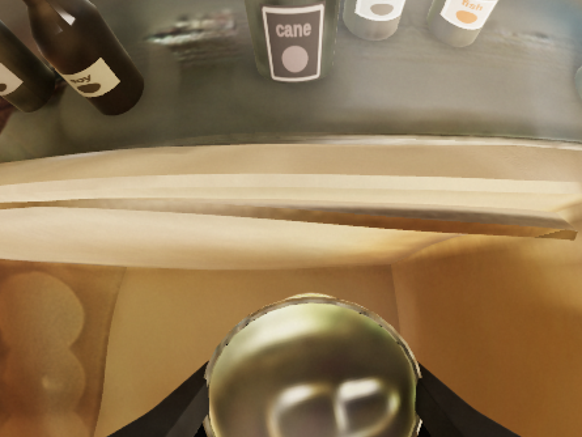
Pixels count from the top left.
<question>Please compute the straight-line distance between the dark bottle at (62, 33) and the small bottle at (370, 12). I need it in meters. Number only.</question>
<answer>0.260</answer>
<question>camera to the dark bottle at (62, 33) distance pls
I need it in meters. Number only.</question>
<answer>0.222</answer>
<question>Check if the point at (394, 331) is closer to camera than the small bottle at (370, 12).</question>
<answer>Yes</answer>
<question>Tell which is farther away: the point at (436, 416) or the point at (102, 32).</question>
<answer>point at (102, 32)</answer>
<question>Which one's nearer, the point at (569, 199) or the point at (287, 302)?</question>
<answer>point at (569, 199)</answer>
<question>what depth is the point at (332, 196) at
I need it in meters. Number only.</question>
<answer>0.079</answer>
<question>distance camera the can at (325, 404)
I need it in meters. Number only.</question>
<answer>0.087</answer>
<question>What is the distance between the camera and the point at (330, 58)? I need it in meters. Number only.</question>
<answer>0.318</answer>
